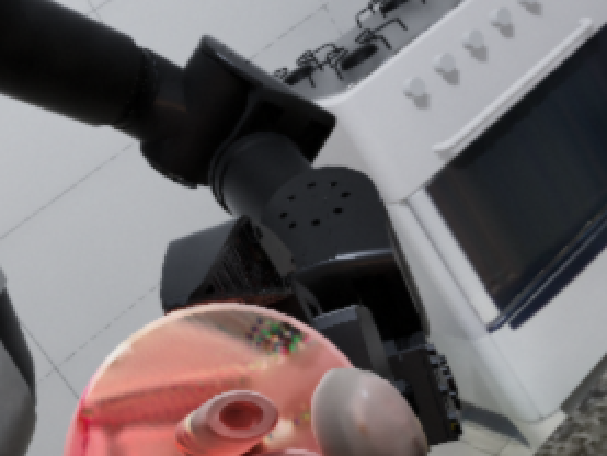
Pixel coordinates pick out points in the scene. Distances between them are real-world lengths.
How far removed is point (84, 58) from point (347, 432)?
1.610 ft

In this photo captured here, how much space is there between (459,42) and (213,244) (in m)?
1.393

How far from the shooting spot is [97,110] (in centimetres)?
62.0

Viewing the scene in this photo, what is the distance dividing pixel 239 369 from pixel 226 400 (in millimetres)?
28

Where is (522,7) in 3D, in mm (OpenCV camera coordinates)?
(438, -450, 1613)

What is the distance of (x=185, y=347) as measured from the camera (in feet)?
0.643

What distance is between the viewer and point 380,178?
148.2 cm

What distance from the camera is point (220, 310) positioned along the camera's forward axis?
7.91 inches

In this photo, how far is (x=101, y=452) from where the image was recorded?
0.188m

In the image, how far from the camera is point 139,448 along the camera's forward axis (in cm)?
18.9

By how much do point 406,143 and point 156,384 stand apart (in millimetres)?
1324

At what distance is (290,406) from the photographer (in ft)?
0.638

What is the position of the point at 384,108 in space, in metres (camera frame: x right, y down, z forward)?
(0.145, -0.223, 1.458)

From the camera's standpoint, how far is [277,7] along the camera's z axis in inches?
81.75

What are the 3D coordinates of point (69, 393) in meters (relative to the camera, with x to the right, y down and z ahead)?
(-0.552, 0.383, 1.822)

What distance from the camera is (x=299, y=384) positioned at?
19.6cm
